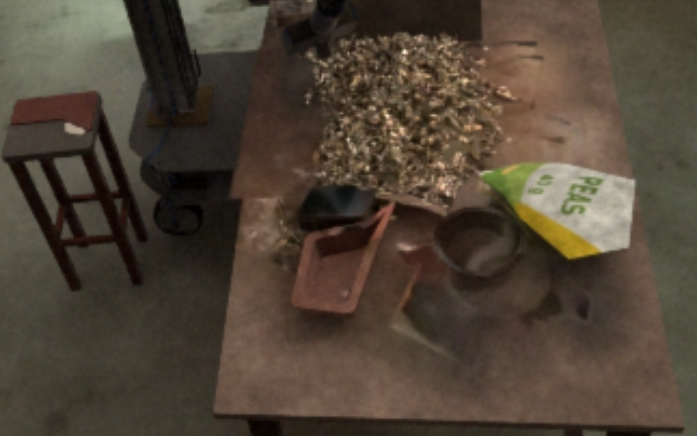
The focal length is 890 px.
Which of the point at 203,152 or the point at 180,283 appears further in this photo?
the point at 180,283

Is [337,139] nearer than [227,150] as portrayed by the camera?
Yes

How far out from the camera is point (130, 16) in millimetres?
2434

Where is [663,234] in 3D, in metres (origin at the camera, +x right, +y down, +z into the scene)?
(0.946, 0.050, 2.809)

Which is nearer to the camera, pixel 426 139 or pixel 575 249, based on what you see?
pixel 575 249

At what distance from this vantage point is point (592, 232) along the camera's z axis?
64.28 inches

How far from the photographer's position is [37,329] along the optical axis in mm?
2706

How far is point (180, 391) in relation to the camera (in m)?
2.530

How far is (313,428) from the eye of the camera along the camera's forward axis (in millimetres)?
2432

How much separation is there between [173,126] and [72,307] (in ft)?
2.185

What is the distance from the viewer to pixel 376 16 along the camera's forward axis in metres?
2.094

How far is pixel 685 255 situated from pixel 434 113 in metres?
1.223

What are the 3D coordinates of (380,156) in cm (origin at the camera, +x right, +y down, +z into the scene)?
(6.4, -12.6, 183.9)

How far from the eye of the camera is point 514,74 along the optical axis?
203.4 centimetres

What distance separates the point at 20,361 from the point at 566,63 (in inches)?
69.89

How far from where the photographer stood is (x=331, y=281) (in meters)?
1.676

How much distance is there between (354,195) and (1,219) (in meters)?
1.790
